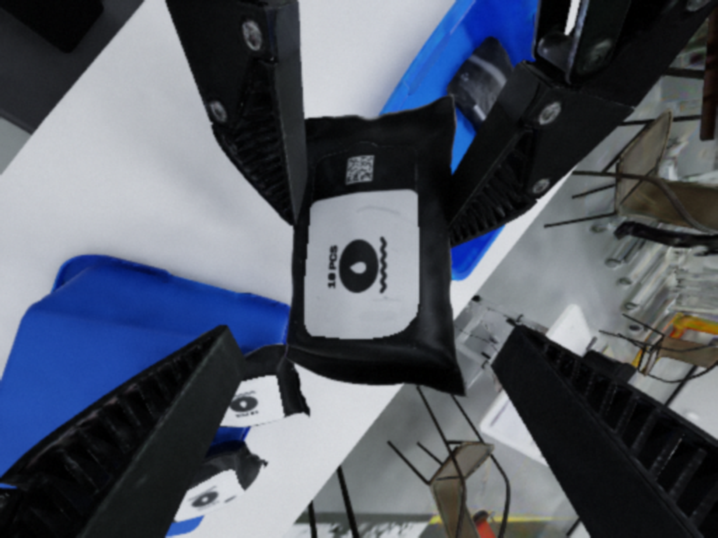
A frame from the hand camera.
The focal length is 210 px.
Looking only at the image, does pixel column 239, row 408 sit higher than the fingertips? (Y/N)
N.
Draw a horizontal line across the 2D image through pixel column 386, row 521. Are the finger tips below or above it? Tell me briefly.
In the 2D image, the finger tips are above pixel column 386, row 521.
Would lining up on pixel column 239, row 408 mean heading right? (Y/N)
N
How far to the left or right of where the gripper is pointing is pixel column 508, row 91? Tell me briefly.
Best guess: 1.7in to the right.
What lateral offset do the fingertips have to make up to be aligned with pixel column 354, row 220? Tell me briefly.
Best guess: 0.3in to the left.
